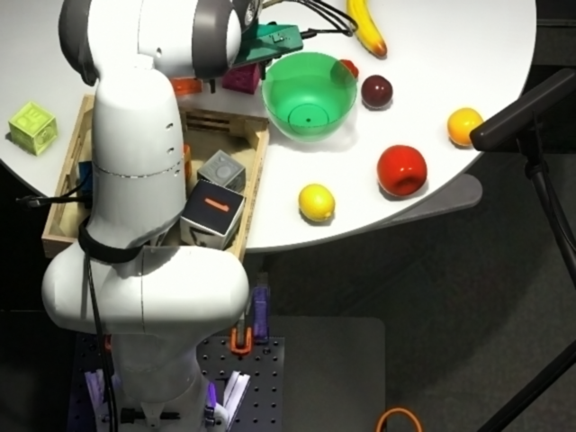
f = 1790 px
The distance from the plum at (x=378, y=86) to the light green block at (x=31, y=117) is fifty-six centimetres.
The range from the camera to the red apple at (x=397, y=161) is two hundred seventy-seven centimetres.
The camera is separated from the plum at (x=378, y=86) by two hundred eighty-nine centimetres.
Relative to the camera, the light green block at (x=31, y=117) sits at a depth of two hundred eighty-five centimetres.
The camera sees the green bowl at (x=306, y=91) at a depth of two hundred ninety-three centimetres.
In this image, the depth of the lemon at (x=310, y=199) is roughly two hundred seventy-six centimetres.
